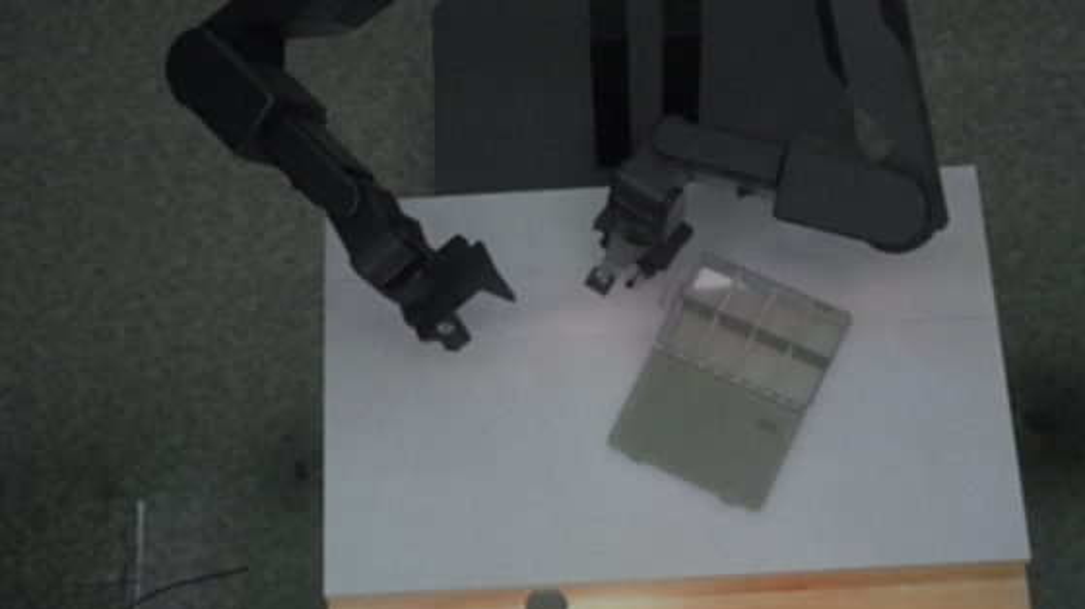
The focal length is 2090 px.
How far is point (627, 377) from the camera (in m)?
2.47
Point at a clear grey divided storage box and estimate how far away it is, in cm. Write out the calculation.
Position in the image: (732, 419)
Opposite edges: (679, 478), (769, 279)
Size in the image = √((769 − 679)² + (478 − 279)²) = 218 px
True size ≈ 26.7 cm
Depth = focal length × true size ÷ size in the image = 2090 × 26.7 ÷ 218 = 256.0 cm
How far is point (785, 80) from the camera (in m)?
3.04
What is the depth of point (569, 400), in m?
2.46
